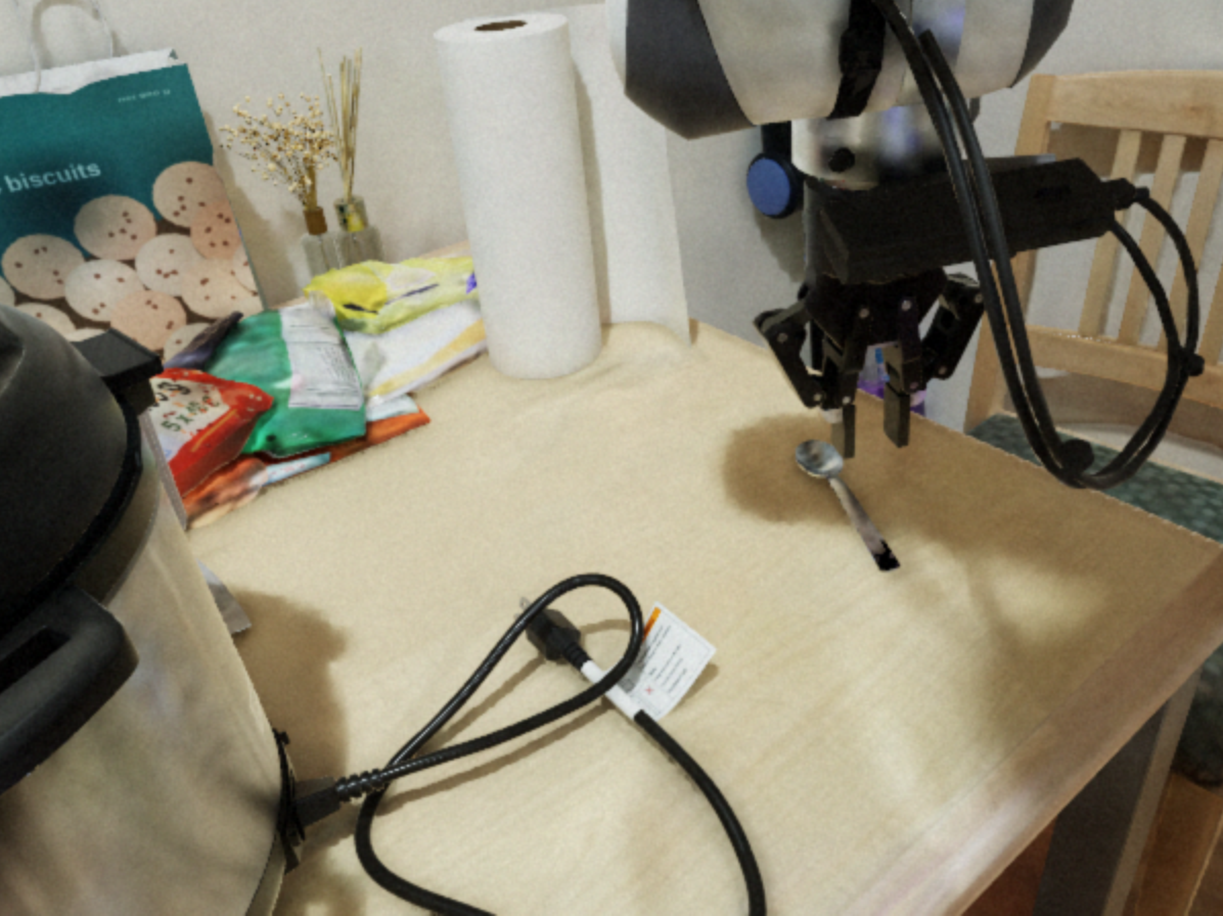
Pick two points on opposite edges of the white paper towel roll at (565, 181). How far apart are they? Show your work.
True size ≈ 28.9 cm
Edges: (536, 10), (596, 359)
Size in pixels = sqrt((596 - 536)^2 + (359 - 10)^2) = 354 px
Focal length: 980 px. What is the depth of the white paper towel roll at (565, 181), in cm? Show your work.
Distance = focal length * true size / size in pixels = 980 * 28.9 / 354 = 80.0 cm
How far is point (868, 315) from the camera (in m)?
0.548
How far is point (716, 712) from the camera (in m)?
0.520
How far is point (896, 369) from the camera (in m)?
0.583
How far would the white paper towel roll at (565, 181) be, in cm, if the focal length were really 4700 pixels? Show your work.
Distance = focal length * true size / size in pixels = 4700 * 28.9 / 354 = 383.7 cm
